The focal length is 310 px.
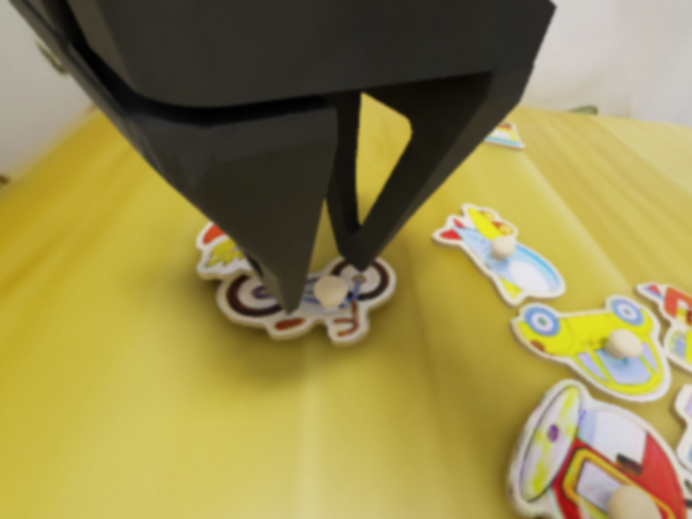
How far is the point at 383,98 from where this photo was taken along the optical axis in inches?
3.06

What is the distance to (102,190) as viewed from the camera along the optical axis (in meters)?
0.181

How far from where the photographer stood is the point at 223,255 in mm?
139

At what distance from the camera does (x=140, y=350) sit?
4.59 inches

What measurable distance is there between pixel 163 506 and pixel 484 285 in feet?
0.423

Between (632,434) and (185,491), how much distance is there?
13.4 centimetres

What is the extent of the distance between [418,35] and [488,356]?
10.4cm

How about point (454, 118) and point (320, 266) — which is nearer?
point (454, 118)

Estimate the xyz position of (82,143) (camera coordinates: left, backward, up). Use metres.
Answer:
(0.132, -0.212, 0.059)

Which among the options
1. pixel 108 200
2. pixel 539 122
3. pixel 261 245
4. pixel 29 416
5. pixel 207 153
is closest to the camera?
pixel 207 153

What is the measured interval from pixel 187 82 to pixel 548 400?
12.0cm

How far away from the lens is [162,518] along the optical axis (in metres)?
0.082

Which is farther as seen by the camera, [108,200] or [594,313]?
[108,200]

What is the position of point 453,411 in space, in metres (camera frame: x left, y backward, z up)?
(-0.037, -0.094, -0.051)

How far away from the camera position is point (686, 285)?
0.427 feet

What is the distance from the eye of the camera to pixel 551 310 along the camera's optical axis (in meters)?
0.118

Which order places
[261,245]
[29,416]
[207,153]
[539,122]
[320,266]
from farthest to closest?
1. [539,122]
2. [320,266]
3. [29,416]
4. [261,245]
5. [207,153]

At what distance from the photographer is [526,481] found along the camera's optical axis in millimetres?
75

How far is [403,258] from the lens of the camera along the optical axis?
0.480ft

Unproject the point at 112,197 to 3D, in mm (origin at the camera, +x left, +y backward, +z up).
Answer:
(101, -177, 26)

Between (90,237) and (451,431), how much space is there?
6.33 inches

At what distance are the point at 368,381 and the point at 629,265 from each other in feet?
0.521
